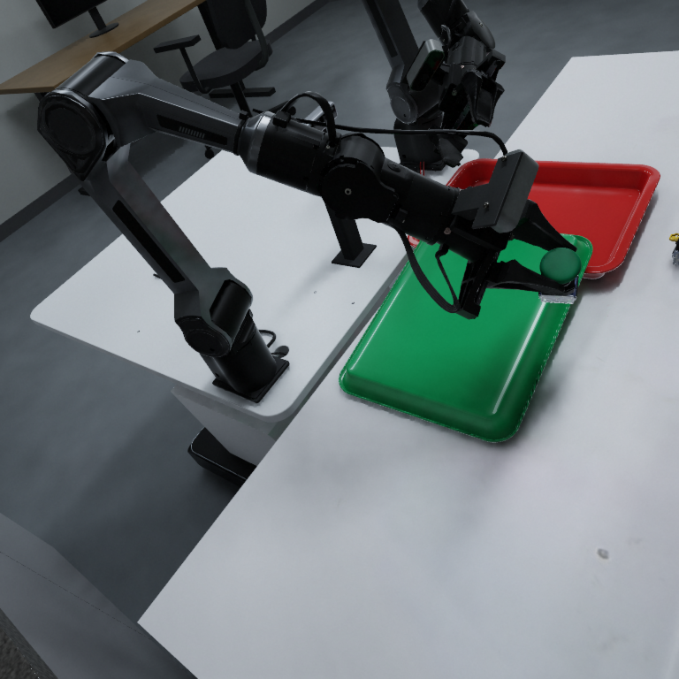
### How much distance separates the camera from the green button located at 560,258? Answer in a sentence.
That's 527mm.

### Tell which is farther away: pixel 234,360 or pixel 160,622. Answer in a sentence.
Pixel 234,360 lies farther out.

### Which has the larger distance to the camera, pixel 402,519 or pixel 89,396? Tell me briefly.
Pixel 89,396, I'd say.

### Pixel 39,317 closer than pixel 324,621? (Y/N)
N.

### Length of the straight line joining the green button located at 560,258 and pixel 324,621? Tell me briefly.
approx 420mm

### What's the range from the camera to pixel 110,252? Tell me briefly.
Looks like 1222mm.

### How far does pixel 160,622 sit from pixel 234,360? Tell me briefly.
Just about 313mm.

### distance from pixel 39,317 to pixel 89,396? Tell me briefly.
Around 1077mm, point to point.

